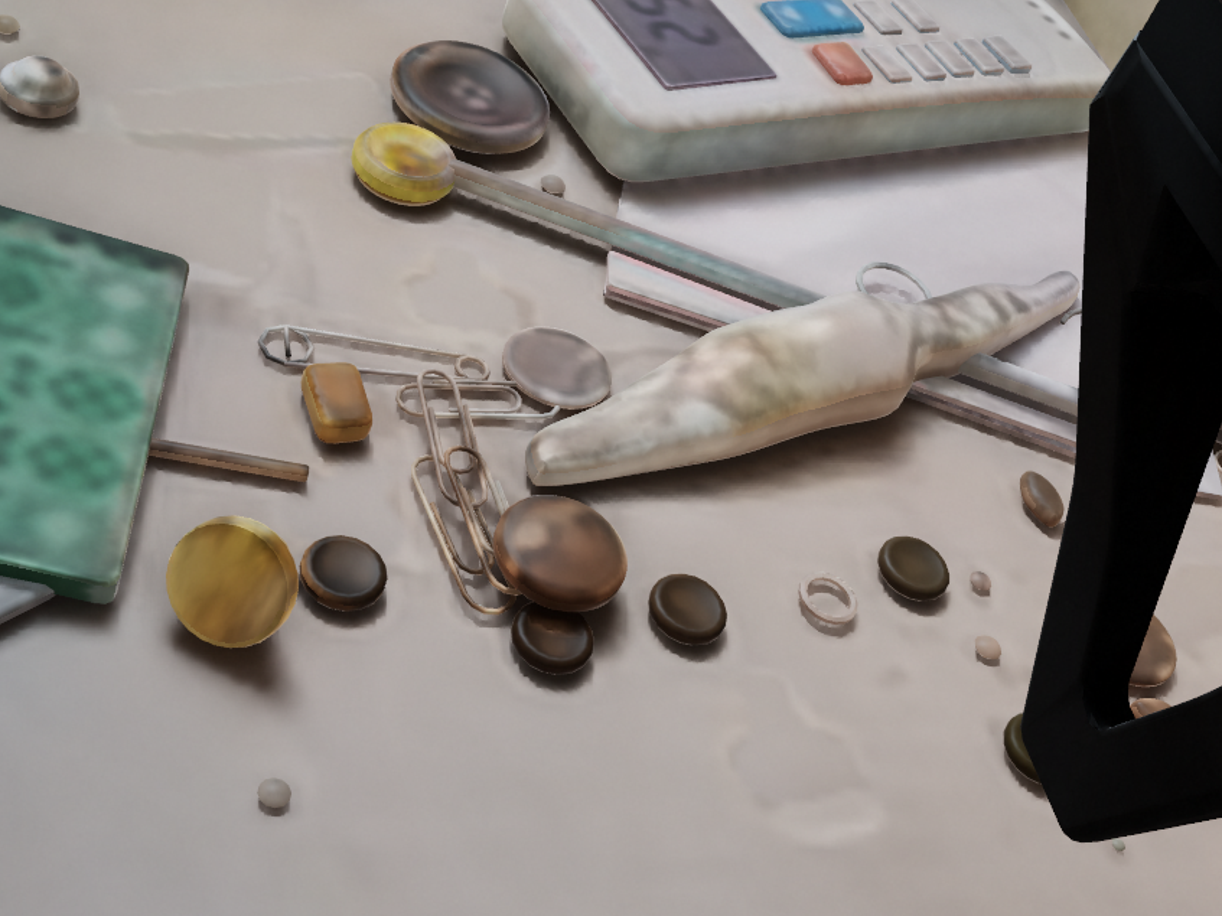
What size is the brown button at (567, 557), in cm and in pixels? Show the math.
Actual size: about 2.0 cm
Edge pixels: (497, 522), (621, 584)
Size in the image = sqrt((621 - 497)^2 + (584 - 522)^2) = 139 px
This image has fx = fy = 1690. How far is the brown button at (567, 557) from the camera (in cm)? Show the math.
Depth = focal length * actual size / size in the image = 1690 * 2.0 / 139 = 24.3 cm
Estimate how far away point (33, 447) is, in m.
0.234
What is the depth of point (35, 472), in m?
0.231
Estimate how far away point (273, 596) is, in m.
0.223
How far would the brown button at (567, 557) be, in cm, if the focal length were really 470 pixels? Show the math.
Depth = focal length * actual size / size in the image = 470 * 2.0 / 139 = 6.8 cm
